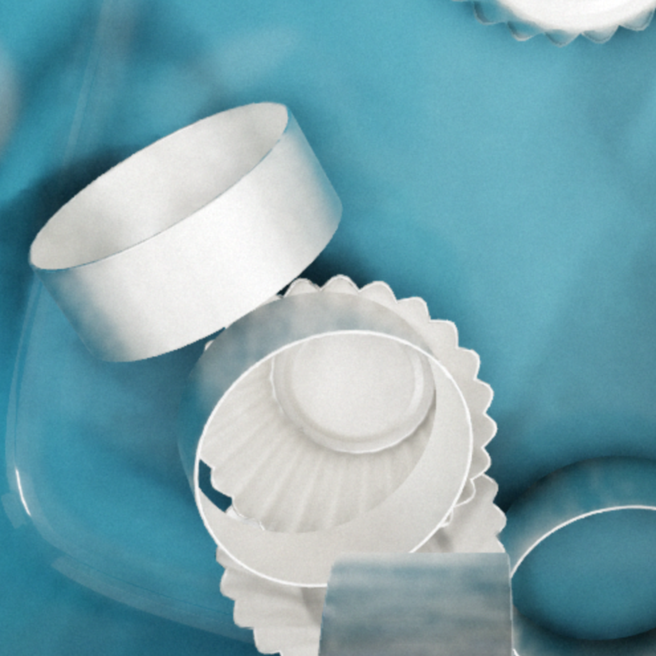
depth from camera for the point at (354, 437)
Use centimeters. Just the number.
26.4
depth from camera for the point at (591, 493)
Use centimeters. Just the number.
26.1
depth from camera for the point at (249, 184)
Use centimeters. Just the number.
20.2
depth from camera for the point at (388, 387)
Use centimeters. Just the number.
25.9
